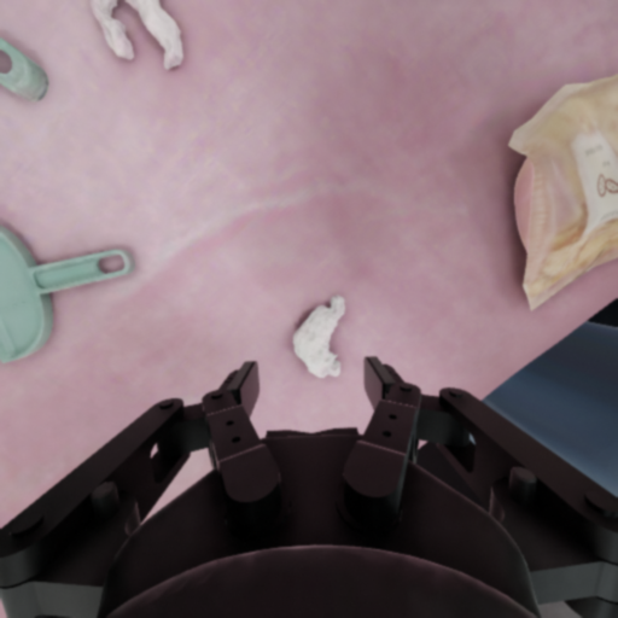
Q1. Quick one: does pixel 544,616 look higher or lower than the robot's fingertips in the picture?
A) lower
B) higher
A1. A) lower

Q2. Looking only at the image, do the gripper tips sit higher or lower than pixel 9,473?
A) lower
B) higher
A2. B) higher

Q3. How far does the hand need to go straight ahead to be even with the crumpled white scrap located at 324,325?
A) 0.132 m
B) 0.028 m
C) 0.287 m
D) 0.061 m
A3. D) 0.061 m

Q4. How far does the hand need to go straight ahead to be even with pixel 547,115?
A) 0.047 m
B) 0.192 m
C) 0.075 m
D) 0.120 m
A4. A) 0.047 m

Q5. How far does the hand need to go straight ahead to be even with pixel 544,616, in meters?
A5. 0.014 m

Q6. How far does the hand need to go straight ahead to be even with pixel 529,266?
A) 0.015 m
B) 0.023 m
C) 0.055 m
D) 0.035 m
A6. C) 0.055 m

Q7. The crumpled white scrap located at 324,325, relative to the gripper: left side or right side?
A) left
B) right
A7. B) right

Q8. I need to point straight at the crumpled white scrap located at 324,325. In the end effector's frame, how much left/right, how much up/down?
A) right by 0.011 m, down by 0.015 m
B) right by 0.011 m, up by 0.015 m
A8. B) right by 0.011 m, up by 0.015 m

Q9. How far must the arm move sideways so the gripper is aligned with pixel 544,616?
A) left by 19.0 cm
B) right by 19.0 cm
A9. B) right by 19.0 cm

